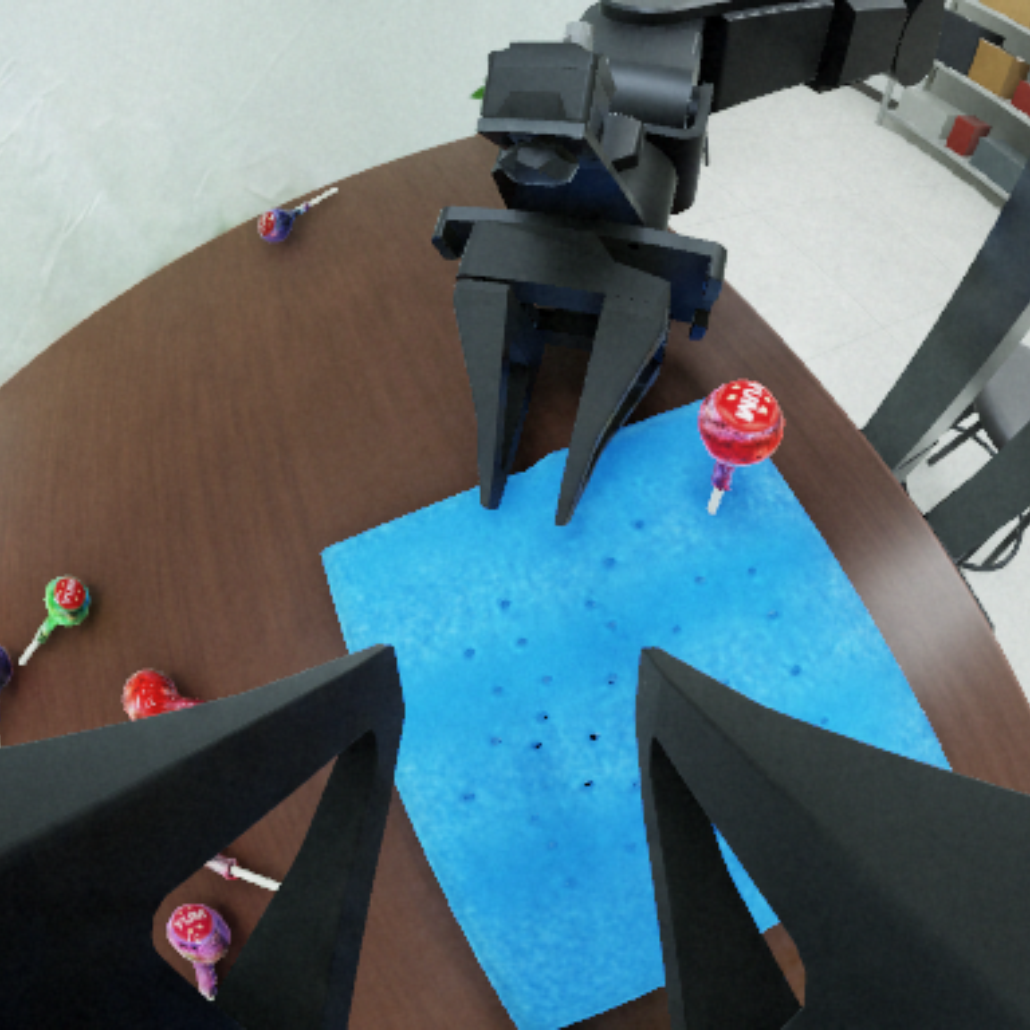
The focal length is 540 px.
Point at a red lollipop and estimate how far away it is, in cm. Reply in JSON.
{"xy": [755, 433], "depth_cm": 14.1}
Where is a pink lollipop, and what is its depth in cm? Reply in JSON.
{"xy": [205, 942], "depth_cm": 12.3}
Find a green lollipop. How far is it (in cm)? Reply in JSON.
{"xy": [60, 591], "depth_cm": 18.2}
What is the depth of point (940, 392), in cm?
31.3
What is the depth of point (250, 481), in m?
0.232
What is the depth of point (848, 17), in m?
0.181
